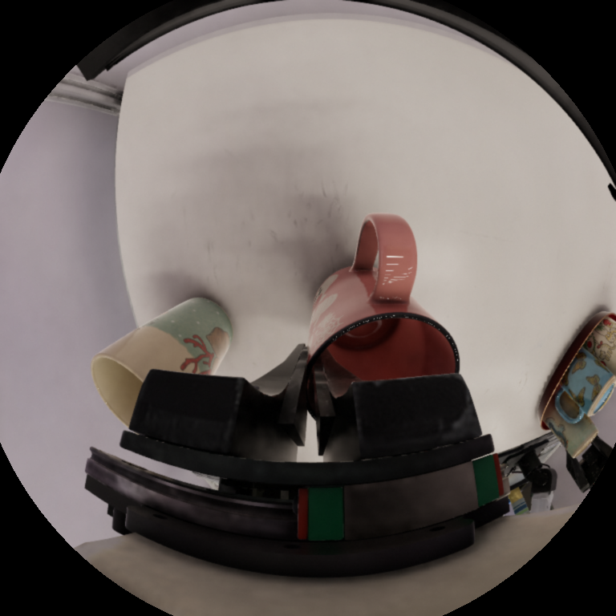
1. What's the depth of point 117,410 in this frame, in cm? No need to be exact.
14 centimetres.
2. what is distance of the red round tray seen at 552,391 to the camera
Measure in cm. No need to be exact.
23 centimetres.
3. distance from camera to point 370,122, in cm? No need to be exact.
16 centimetres.
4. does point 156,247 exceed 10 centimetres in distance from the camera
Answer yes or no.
Yes.
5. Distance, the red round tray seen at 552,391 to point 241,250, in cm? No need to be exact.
55 centimetres.
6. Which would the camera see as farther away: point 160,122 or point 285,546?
Point 160,122.
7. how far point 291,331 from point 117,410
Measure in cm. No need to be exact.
20 centimetres.
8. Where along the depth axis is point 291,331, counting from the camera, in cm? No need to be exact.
25 centimetres.
